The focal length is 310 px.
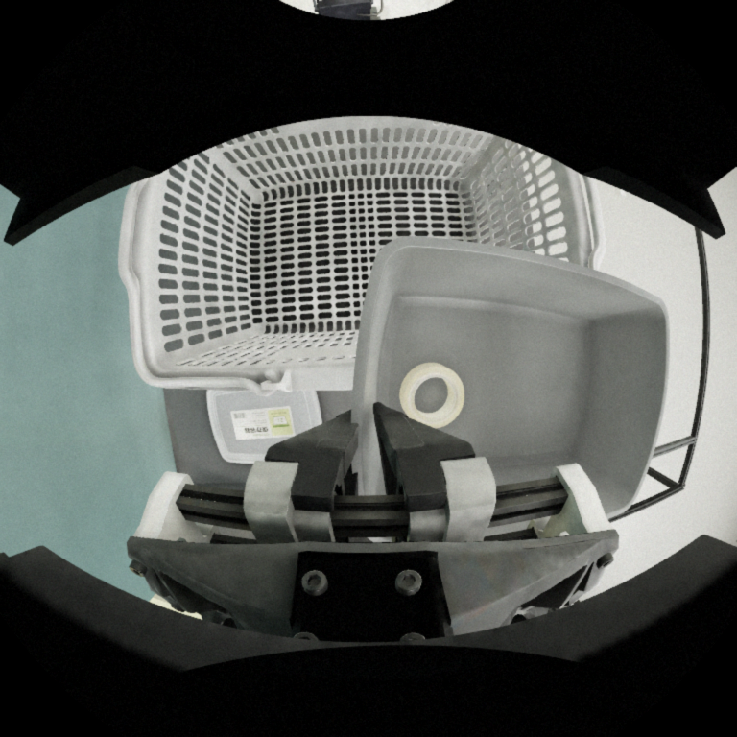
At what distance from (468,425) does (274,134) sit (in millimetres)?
404

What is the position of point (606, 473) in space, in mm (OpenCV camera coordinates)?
(183, 81, 174)

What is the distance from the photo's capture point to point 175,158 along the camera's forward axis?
0.45 inches

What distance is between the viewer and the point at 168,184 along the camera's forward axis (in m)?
0.446

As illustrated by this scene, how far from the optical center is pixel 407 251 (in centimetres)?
12.4

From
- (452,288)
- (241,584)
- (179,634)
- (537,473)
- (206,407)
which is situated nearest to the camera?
(179,634)

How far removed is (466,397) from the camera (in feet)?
0.683

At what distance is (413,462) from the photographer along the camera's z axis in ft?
0.287

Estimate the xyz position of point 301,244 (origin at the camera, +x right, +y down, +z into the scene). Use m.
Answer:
(-0.108, -0.202, 0.460)

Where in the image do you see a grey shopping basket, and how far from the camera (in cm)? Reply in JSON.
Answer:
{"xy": [146, 250], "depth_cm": 23.2}

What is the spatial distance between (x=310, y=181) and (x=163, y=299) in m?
0.346

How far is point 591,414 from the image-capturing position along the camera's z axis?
0.668 feet

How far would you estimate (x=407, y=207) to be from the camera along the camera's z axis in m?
0.452

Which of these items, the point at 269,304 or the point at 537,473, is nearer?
the point at 537,473

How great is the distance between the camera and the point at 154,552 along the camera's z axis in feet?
0.193

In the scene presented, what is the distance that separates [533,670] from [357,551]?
0.043 metres

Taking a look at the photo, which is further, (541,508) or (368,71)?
(541,508)

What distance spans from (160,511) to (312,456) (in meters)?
0.056
